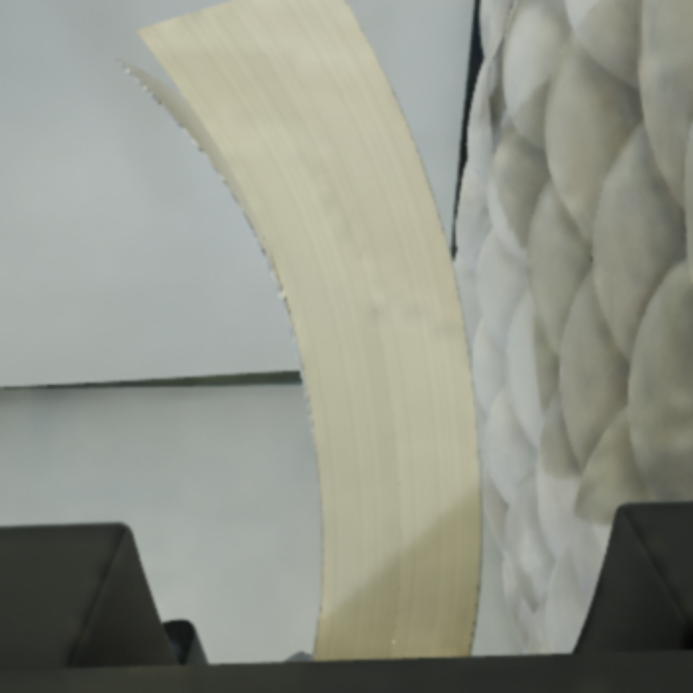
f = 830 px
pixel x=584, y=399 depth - 0.313 meters.
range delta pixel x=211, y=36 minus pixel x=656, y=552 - 0.075 meters.
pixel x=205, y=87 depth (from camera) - 0.121 meters.
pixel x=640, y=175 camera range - 0.258 meters.
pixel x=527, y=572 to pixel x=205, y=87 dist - 0.344 meters.
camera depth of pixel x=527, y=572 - 0.411 meters.
